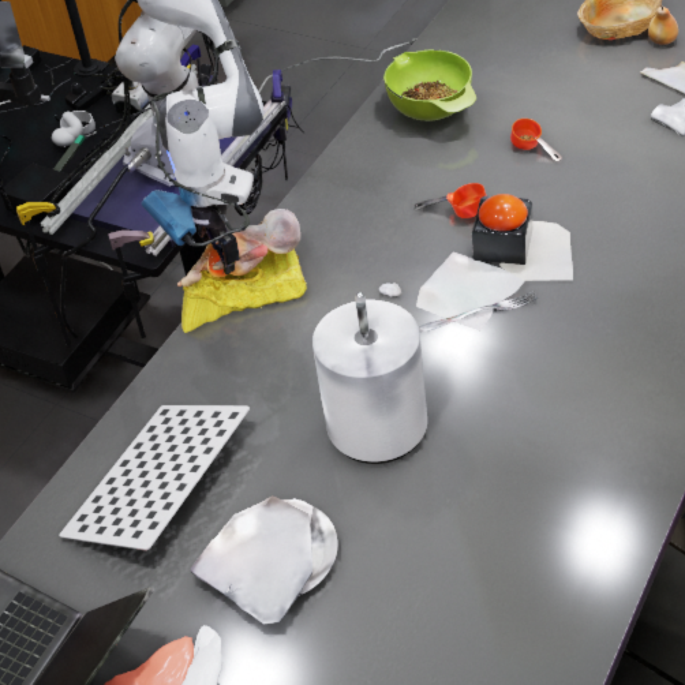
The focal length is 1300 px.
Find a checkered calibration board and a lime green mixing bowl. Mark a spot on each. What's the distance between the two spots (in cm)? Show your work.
Checkered calibration board: pixel (133, 493), depth ≈ 210.1 cm
Lime green mixing bowl: pixel (425, 60), depth ≈ 285.8 cm
Gap in the image plane ≈ 96.6 cm
Depth gap = 285.8 − 210.1 = 75.7 cm
Straight-line distance = √(gap in the image plane² + depth gap²) = √(96.6² + 75.7²) = 122.7 cm
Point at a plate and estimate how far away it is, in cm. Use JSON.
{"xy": [255, 568], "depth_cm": 196.3}
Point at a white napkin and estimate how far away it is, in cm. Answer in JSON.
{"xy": [450, 295], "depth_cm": 240.0}
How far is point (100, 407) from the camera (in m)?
3.530
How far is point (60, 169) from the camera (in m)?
2.898
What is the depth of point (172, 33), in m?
2.613
